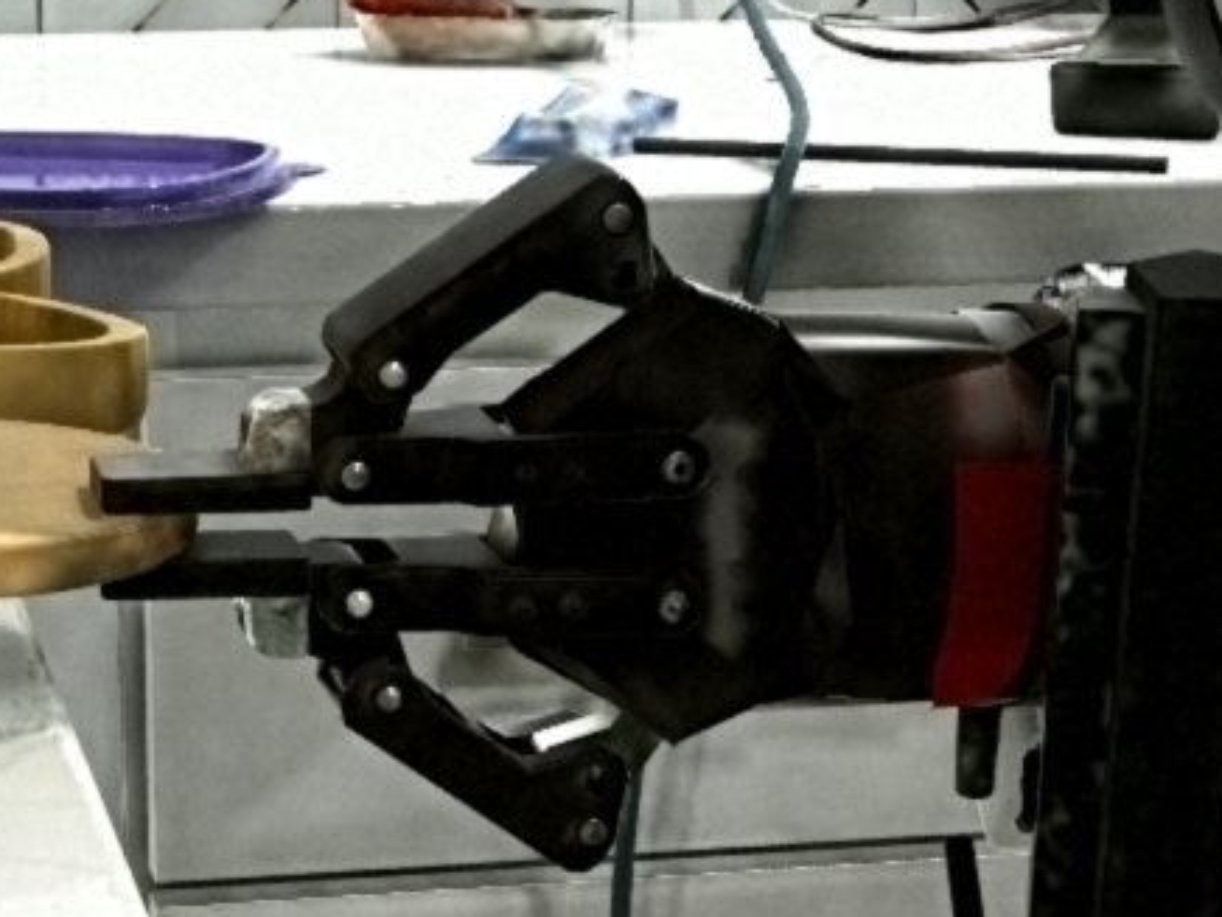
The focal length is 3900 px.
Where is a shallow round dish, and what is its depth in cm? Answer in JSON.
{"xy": [533, 32], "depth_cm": 180.0}
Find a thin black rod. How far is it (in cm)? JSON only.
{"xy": [1133, 164], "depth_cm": 139.5}
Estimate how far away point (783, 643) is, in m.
0.707
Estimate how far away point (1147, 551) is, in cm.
62.5
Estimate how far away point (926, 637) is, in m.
0.693
